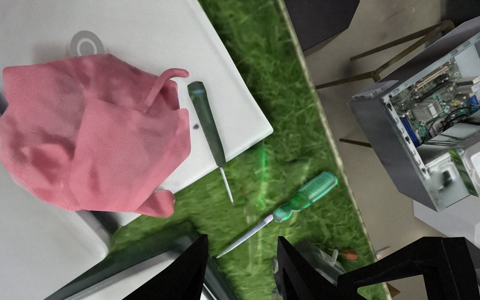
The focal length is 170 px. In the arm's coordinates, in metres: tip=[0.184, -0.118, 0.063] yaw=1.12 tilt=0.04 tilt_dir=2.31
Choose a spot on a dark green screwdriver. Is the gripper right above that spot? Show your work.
Dark green screwdriver: pixel (216, 147)
Going straight down, the gripper lands at: (242, 177)
Gap right in the image ≈ -0.027 m
Gap up in the image ≈ 0.041 m
Image right, in the arm's axes = (cos(yaw), sin(yaw)) = (cos(1.12), sin(1.12)) = (0.436, 0.900)
Image up, in the arm's axes = (-sin(yaw), cos(yaw)) = (-0.900, 0.436)
Move = gap right × image right + gap up × image up = -0.027 × (0.436, 0.900) + 0.041 × (-0.900, 0.436) = (-0.049, -0.006) m
Target = tip + move = (0.184, -0.118) + (-0.049, -0.006) = (0.135, -0.124) m
Length of the move = √((-0.049)² + (-0.006)²) = 0.049 m
Lined up (within 0.02 m)? 0.049 ≥ 0.02, so no
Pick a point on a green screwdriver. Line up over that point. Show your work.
Green screwdriver: pixel (303, 201)
Going straight down, the gripper lands at: (242, 177)
Gap right in the image ≈ 0.066 m
Gap up in the image ≈ -0.018 m
Image right, in the arm's axes = (cos(yaw), sin(yaw)) = (cos(1.12), sin(1.12)) = (0.436, 0.900)
Image up, in the arm's axes = (-sin(yaw), cos(yaw)) = (-0.900, 0.436)
Move = gap right × image right + gap up × image up = 0.066 × (0.436, 0.900) + (-0.018) × (-0.900, 0.436) = (0.045, 0.052) m
Target = tip + move = (0.184, -0.118) + (0.045, 0.052) = (0.229, -0.066) m
Length of the move = √(0.045² + 0.052²) = 0.069 m
Lined up before the move (within 0.02 m)? 0.069 ≥ 0.02, so no
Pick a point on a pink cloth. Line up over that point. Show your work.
Pink cloth: pixel (135, 117)
Going straight down, the gripper lands at: (242, 177)
Gap right in the image ≈ -0.085 m
Gap up in the image ≈ 0.072 m
Image right, in the arm's axes = (cos(yaw), sin(yaw)) = (cos(1.12), sin(1.12)) = (0.436, 0.900)
Image up, in the arm's axes = (-sin(yaw), cos(yaw)) = (-0.900, 0.436)
Move = gap right × image right + gap up × image up = -0.085 × (0.436, 0.900) + 0.072 × (-0.900, 0.436) = (-0.102, -0.045) m
Target = tip + move = (0.184, -0.118) + (-0.102, -0.045) = (0.082, -0.163) m
Length of the move = √((-0.102)² + (-0.045)²) = 0.111 m
Lined up before the move (within 0.02 m)? 0.111 ≥ 0.02, so no
